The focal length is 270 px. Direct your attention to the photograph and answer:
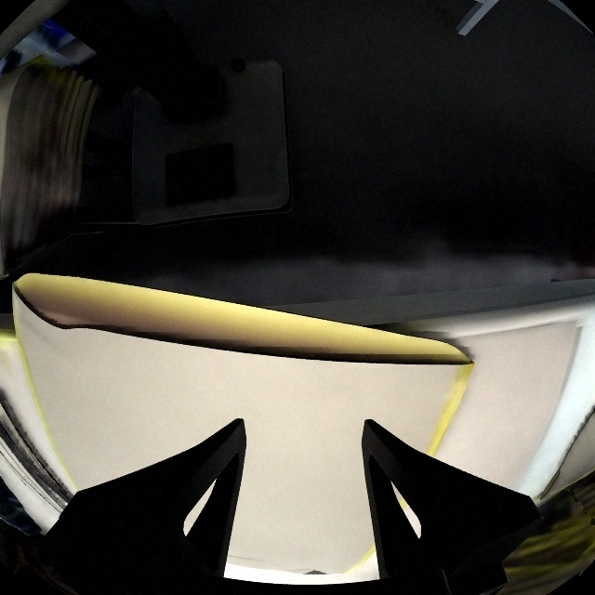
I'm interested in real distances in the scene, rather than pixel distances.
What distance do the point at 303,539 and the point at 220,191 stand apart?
726mm

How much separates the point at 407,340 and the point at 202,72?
0.719m

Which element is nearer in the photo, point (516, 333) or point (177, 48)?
point (516, 333)

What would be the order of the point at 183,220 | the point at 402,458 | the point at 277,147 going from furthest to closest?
the point at 183,220, the point at 277,147, the point at 402,458

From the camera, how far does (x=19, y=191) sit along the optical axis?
269 millimetres

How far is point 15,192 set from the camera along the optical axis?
263mm

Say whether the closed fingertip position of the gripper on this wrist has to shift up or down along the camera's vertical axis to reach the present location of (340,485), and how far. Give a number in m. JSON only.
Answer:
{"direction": "down", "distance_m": 0.104}

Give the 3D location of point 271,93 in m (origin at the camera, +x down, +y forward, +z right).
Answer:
(-0.551, 0.594, -0.069)

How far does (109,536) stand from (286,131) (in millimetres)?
862

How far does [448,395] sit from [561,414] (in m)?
0.211

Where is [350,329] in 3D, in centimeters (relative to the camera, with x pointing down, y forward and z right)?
(1.9, 16.3, 3.2)

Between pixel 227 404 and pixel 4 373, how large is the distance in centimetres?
32.5

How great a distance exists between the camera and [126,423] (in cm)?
18.3

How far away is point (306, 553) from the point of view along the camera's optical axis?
0.229 metres

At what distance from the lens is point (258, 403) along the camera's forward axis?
0.563ft

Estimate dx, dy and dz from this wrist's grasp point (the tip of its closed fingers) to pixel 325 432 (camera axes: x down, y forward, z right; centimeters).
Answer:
(4.0, 7.3, 1.7)

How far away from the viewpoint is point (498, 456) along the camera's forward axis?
7.85 inches

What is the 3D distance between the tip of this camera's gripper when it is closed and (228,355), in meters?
0.078

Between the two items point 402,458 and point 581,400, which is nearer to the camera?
point 402,458

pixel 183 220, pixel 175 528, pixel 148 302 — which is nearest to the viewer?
pixel 175 528

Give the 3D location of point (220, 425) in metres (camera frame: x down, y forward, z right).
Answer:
(0.092, 0.177, -0.055)

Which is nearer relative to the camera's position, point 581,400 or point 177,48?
point 581,400

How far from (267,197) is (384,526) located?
27.35 inches

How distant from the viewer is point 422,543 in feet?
0.128

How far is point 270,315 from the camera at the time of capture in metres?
0.162

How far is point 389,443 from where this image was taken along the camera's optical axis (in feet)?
0.240

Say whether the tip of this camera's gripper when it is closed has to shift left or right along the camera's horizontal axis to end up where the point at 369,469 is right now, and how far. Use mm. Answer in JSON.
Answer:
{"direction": "right", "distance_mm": 24}
